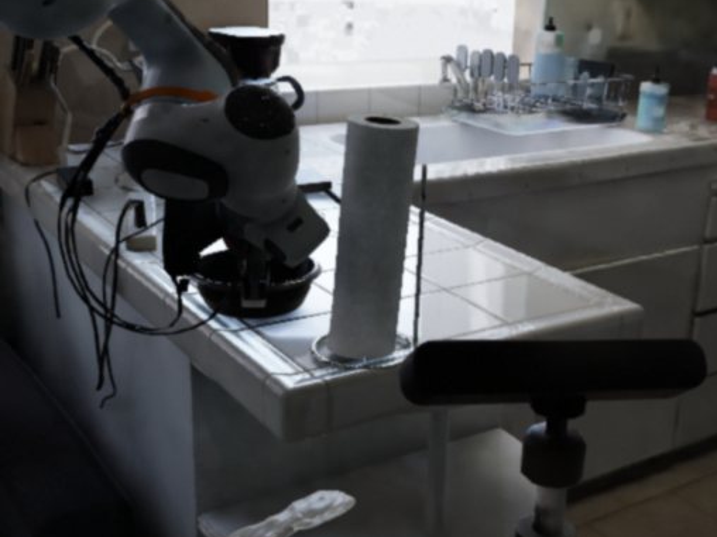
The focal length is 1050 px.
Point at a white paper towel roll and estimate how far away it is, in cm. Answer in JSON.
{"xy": [380, 214], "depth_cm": 119.5}
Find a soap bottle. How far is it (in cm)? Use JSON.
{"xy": [541, 72], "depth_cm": 281.1}
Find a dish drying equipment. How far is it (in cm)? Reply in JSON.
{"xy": [508, 116], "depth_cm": 279.2}
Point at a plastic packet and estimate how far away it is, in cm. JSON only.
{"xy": [297, 516], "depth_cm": 148.8}
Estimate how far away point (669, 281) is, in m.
2.685
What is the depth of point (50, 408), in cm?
184.4
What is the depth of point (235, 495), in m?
1.534
